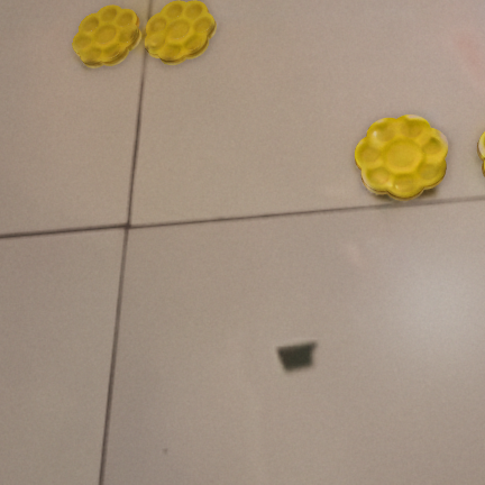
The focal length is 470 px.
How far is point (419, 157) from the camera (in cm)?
46.1
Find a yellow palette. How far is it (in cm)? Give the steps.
Location: (113, 27)
Edges: (82, 61), (132, 10)
Apparent size = √((132 − 82)² + (61 − 10)²) = 71 px
Real size ≈ 9.1 cm
Depth = focal length × real size ÷ apparent size = 470 × 9.1 ÷ 71 = 60.2 cm
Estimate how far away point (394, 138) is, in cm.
47.2
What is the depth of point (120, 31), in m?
0.589
